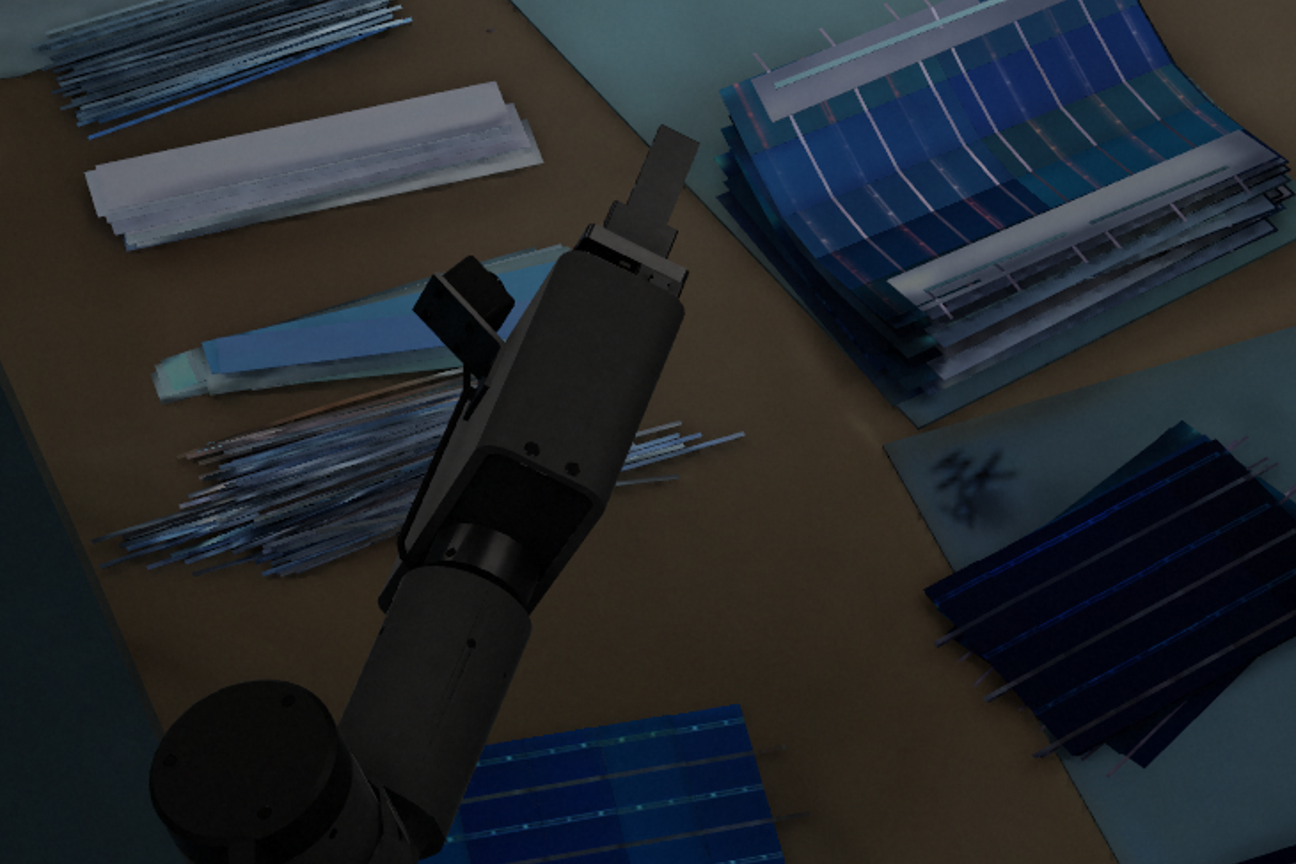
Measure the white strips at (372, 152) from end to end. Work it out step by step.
Actual size: about 21.3 cm
Opposite edges: (95, 211), (527, 120)
Size in pixels = sqrt((527 - 95)^2 + (211 - 120)^2) = 441 px
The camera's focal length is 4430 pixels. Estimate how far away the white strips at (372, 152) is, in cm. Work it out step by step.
Distance = focal length * actual size / size in pixels = 4430 * 21.3 / 441 = 214.0 cm
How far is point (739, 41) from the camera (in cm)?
220.0
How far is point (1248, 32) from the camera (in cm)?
221.1
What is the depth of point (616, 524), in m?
1.98
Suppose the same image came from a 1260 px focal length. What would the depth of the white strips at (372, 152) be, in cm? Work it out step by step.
Distance = focal length * actual size / size in pixels = 1260 * 21.3 / 441 = 60.9 cm
